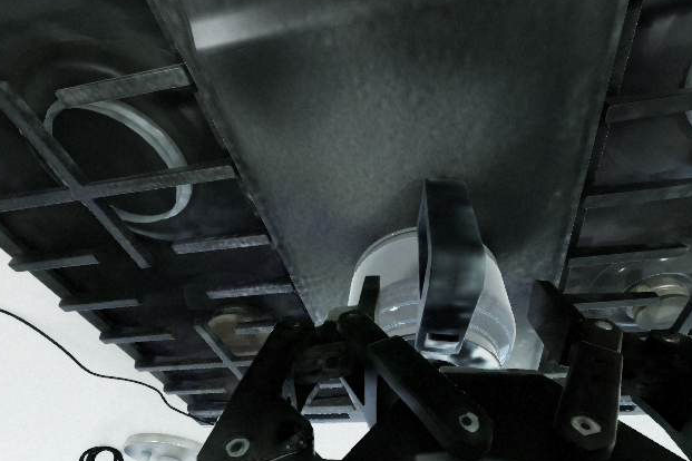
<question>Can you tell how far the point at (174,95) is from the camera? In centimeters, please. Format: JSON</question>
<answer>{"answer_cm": 25.4}</answer>
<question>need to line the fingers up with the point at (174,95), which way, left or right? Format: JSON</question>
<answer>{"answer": "left"}</answer>
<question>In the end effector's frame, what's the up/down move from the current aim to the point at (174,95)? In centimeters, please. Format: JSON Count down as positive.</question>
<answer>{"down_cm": -9.7}</answer>
